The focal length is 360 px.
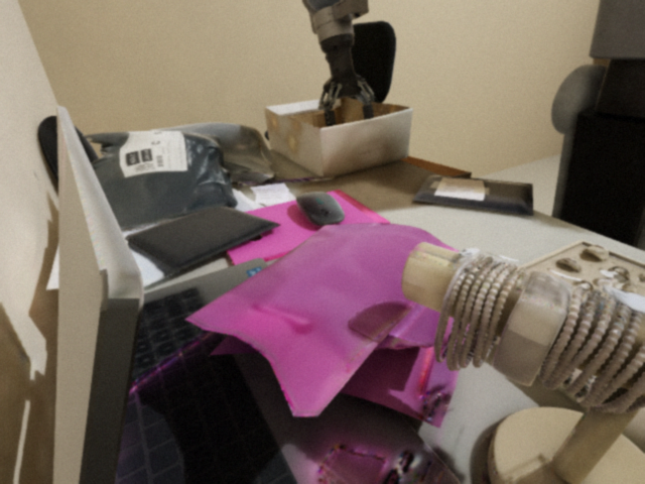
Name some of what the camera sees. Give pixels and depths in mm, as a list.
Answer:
- dark grey shipping bag [161,163]: 601 mm
- flat black slab [155,254]: 471 mm
- dark grey computer mouse [309,205]: 541 mm
- flat black envelope [461,189]: 617 mm
- pink parcel [297,316]: 247 mm

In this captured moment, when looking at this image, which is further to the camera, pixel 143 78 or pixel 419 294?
pixel 143 78

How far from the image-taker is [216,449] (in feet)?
0.772

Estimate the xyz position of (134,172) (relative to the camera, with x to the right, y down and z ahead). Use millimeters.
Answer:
(-302, -111, 584)

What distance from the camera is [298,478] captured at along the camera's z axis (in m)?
0.218

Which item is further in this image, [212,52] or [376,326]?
[212,52]

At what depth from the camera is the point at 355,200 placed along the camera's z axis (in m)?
0.610

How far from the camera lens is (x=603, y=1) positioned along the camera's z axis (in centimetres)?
62.5

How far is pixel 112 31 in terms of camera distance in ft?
4.547

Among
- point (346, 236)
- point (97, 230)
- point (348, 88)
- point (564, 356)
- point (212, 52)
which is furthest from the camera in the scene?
point (212, 52)

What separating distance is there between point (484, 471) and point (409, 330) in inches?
3.82

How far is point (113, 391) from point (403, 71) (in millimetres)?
2290

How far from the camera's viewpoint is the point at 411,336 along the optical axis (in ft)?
0.836

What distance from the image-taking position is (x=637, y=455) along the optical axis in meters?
0.222

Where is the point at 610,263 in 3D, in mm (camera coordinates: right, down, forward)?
(301, 23, 381)

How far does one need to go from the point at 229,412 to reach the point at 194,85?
1636mm

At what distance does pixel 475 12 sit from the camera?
2131 mm

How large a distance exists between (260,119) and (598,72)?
4.579 feet
